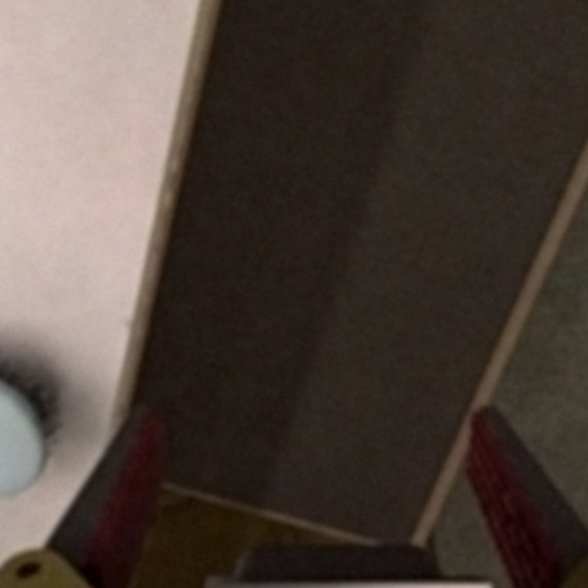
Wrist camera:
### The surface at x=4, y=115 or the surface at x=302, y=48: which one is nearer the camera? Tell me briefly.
The surface at x=4, y=115 is in front.

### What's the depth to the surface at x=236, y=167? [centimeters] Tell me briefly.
Roughly 53.1 centimetres from the viewpoint.

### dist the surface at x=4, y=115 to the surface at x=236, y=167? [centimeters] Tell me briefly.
~24.9 centimetres

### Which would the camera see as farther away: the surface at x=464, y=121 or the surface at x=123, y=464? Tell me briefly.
I think the surface at x=464, y=121.

